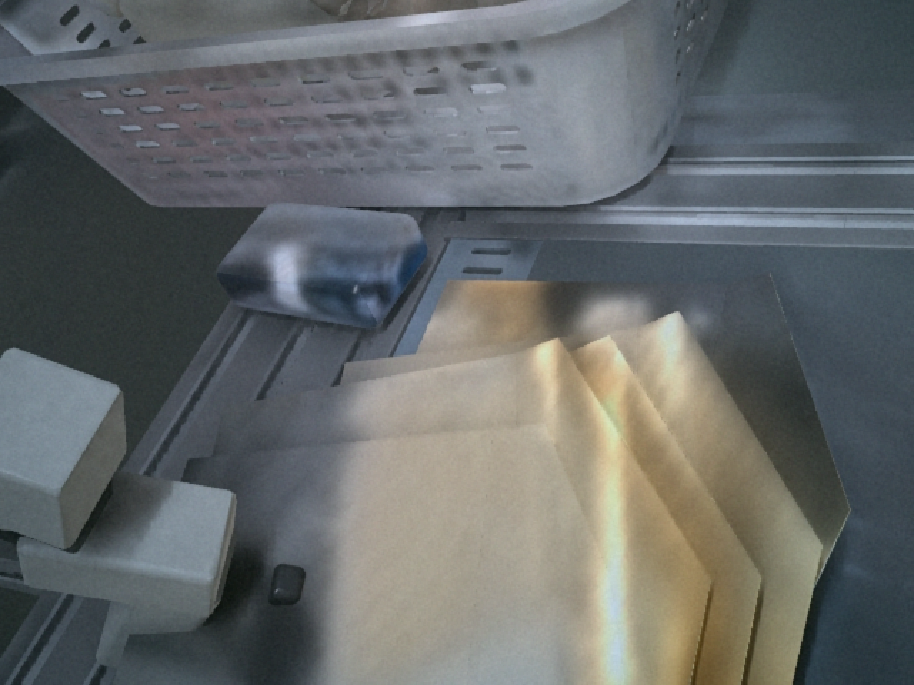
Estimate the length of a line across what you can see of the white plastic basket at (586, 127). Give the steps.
Physical size: about 29.3 cm
Edge pixels: (24, 103), (686, 103)
Apparent size = 686 - 24 = 662 px
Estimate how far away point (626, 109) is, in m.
0.39
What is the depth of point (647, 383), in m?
0.35
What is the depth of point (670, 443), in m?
0.31
